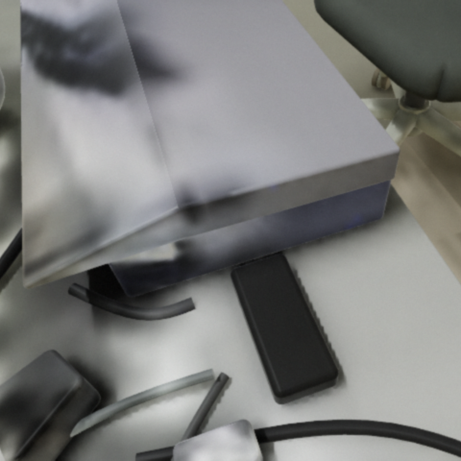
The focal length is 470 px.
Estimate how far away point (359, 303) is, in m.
0.195
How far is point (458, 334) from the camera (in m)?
0.183
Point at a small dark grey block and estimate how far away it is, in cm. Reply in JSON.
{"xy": [33, 408], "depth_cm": 15.8}
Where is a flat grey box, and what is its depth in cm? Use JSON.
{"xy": [131, 151], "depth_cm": 18.6}
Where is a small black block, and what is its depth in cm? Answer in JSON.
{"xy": [300, 361], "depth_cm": 16.8}
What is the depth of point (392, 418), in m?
0.166
